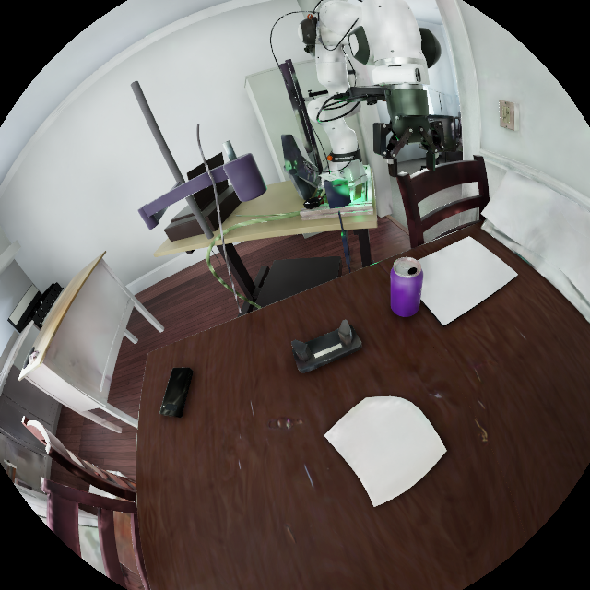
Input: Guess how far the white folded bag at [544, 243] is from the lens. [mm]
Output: 365 mm
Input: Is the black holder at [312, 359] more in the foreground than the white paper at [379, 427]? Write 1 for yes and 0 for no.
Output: 0
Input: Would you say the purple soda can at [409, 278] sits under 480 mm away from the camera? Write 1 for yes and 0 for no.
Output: 1
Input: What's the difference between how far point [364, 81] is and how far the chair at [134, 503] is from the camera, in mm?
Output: 921 mm
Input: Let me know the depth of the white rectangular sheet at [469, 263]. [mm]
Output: 490 mm
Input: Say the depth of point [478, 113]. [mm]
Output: 554 mm
